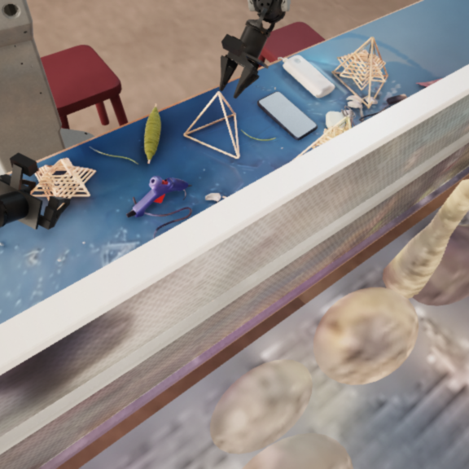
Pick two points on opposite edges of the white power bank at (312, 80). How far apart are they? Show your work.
True size: about 15.6 cm
Edges: (288, 58), (328, 94)
Size in pixels = sqrt((328 - 288)^2 + (94 - 58)^2) = 54 px
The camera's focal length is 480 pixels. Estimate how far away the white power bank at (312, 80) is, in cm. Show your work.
Depth = focal length * true size / size in pixels = 480 * 15.6 / 54 = 138.7 cm
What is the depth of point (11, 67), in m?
1.048
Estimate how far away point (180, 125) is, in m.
1.227
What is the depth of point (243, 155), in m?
1.203
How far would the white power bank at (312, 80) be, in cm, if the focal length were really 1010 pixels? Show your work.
Depth = focal length * true size / size in pixels = 1010 * 15.6 / 54 = 291.8 cm
